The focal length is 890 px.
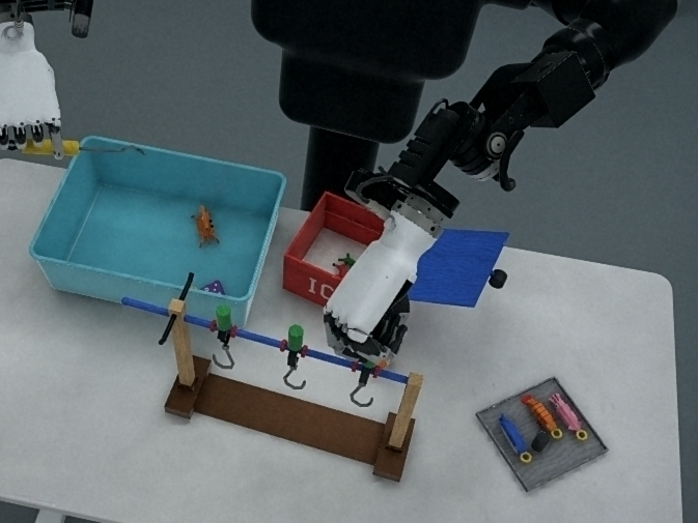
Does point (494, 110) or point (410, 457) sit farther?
point (410, 457)

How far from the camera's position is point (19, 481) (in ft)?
3.578

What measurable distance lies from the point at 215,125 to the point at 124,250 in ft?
3.921

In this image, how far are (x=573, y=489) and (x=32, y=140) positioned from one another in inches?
32.12

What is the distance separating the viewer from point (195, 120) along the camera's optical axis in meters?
2.444

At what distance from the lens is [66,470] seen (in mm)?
1104

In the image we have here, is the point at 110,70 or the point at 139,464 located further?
the point at 110,70

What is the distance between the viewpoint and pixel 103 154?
131.6cm

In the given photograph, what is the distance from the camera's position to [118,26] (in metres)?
2.636

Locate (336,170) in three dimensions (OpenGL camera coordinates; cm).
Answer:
(-2.2, 15.6, -152.2)

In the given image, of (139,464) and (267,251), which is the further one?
(267,251)

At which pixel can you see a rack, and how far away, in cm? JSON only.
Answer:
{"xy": [218, 401], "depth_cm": 117.3}

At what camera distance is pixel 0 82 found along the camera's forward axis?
1041 millimetres

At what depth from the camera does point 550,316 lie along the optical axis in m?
1.300

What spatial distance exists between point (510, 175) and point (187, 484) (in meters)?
1.544

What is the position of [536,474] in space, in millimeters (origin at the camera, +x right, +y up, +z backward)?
(240, -275, -1156)

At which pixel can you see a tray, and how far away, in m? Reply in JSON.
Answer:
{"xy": [557, 452], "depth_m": 1.177}

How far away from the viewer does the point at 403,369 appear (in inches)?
48.44

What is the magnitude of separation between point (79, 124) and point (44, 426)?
1.441 meters
